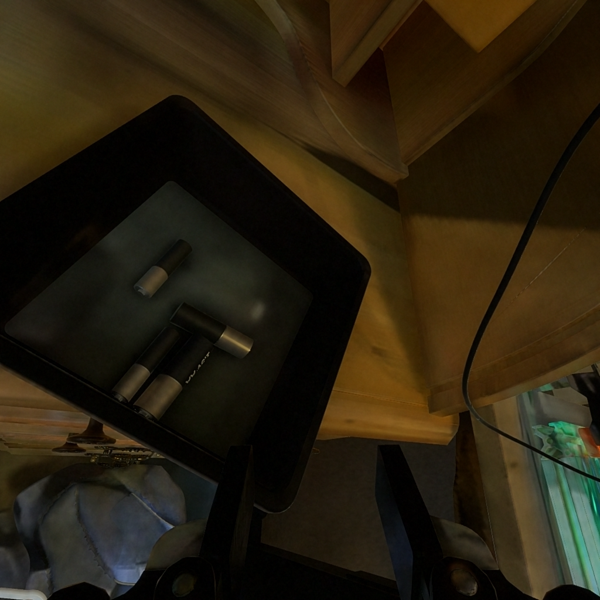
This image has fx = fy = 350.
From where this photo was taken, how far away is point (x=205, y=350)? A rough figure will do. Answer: 8 inches.
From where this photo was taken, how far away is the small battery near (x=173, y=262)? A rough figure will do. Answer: 8 inches.
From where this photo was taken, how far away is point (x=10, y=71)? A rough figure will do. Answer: 8 inches.
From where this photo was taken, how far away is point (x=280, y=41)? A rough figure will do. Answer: 16 inches.
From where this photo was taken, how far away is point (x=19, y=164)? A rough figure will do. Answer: 8 inches.
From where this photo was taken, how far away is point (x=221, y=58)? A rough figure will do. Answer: 13 inches.
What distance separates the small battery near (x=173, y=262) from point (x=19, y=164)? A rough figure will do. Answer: 4 inches.
